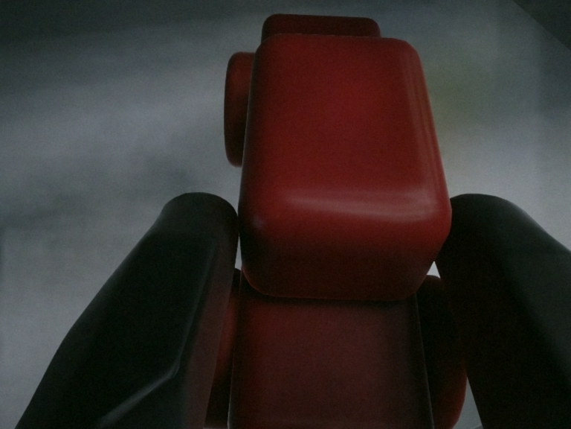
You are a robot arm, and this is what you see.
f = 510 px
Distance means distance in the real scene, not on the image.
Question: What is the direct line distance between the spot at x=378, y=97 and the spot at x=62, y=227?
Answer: 7.9 inches.

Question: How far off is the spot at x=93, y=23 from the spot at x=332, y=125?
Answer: 12.7 inches.

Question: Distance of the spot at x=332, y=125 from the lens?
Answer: 3.5 inches.

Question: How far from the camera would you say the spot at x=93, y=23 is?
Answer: 13.9 inches.

